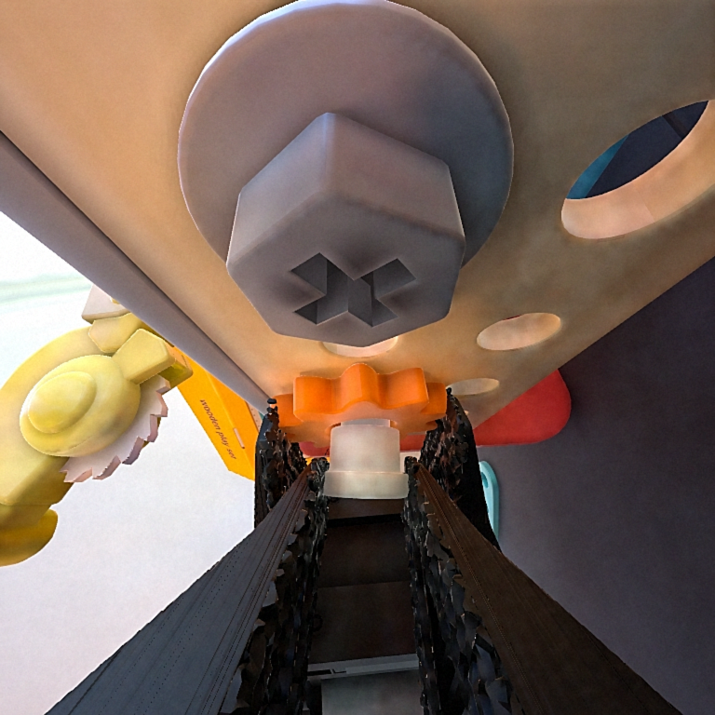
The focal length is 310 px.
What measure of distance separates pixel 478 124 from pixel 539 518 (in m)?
0.279

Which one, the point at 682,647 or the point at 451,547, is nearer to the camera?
the point at 451,547

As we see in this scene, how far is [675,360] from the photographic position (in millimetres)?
114

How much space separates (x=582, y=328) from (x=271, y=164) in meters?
0.067

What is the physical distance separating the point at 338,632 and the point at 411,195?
0.135m

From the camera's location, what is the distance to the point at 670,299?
0.112m

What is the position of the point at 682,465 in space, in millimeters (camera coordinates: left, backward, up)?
(-124, -119, -41)

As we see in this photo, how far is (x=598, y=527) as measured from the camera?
172 mm

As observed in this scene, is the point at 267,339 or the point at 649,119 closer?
the point at 649,119

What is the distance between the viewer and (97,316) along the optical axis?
0.156m

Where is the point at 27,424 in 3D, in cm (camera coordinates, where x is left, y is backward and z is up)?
(13.9, -13.2, -2.8)

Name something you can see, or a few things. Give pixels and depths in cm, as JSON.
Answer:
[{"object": "white toy bolt", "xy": [356, 462], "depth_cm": 8.3}, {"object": "orange toy gear", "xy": [357, 393], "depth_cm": 7.3}, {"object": "grey toy bolt", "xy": [350, 115], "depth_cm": 2.5}]

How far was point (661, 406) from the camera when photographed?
12.3 centimetres

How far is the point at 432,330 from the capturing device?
0.209 feet

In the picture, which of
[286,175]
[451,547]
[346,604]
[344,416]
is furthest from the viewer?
[346,604]

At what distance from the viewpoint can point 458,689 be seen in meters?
0.056

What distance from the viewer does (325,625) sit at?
0.108m

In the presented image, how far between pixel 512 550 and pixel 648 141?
1.047 ft
